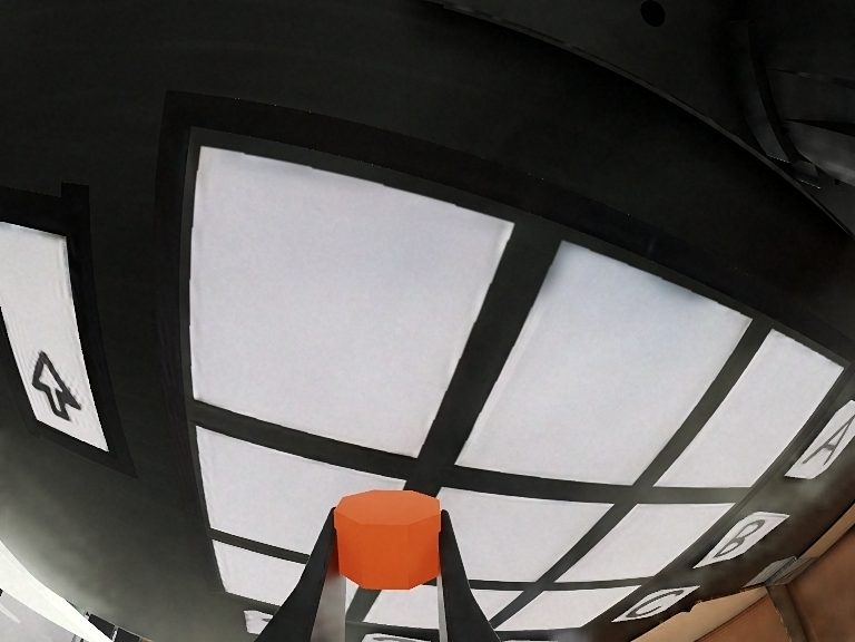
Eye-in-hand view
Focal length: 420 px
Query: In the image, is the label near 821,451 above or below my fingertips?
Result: In the image, the label near 821,451 is above the fingertips.
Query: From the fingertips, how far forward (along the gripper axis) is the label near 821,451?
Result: Still 3.9 centimetres.
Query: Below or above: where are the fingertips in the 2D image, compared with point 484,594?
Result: The fingertips appear above point 484,594 in the 2D image.
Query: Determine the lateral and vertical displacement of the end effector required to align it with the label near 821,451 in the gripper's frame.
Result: Move the gripper 25.3 centimetres to the right and 4.4 centimetres down.
